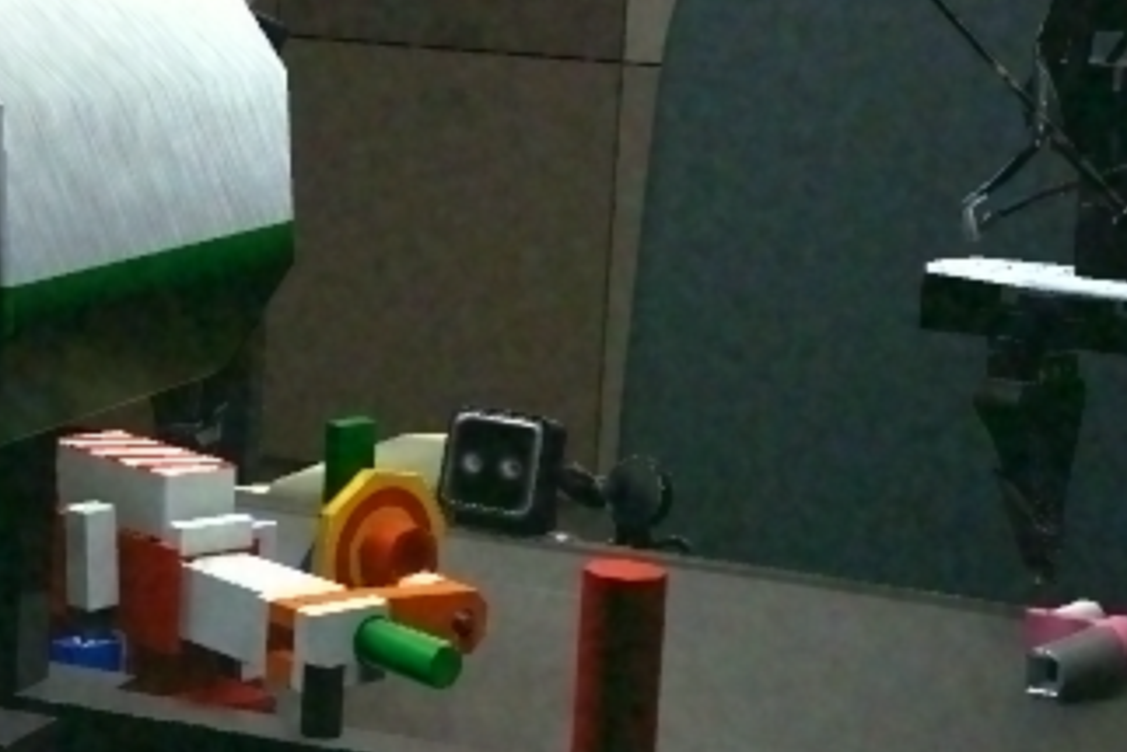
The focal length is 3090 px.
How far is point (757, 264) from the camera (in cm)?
193.4
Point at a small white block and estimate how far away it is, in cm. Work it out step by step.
Pixel: (92, 613)
Edges: (89, 503), (94, 642)
Size in the image = sqrt((94 - 89)**2 + (642 - 503)**2) = 139 px
Physical size ~ 4.9 cm
Distance from the camera = focal length * physical size / size in the image = 3090 * 4.9 / 139 = 108.9 cm
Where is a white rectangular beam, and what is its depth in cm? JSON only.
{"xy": [211, 592], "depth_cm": 101.6}
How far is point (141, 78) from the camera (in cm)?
73.0
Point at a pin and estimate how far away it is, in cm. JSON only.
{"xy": [376, 638], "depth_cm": 97.9}
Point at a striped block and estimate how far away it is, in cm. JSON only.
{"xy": [85, 463], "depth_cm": 106.2}
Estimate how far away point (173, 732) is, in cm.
74.2
